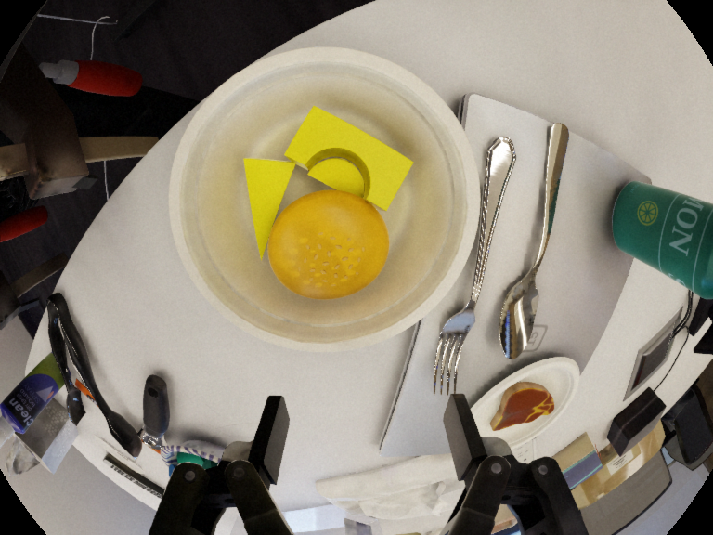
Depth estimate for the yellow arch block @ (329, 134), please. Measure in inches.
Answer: 5.2 in.
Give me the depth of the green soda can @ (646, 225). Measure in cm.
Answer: 12.6 cm.
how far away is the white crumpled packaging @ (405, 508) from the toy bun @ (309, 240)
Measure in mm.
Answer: 407 mm.
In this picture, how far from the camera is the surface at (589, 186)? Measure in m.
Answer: 0.161 m.
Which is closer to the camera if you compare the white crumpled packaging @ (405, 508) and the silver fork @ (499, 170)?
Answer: The silver fork.
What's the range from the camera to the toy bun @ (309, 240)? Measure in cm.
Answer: 14.0 cm.
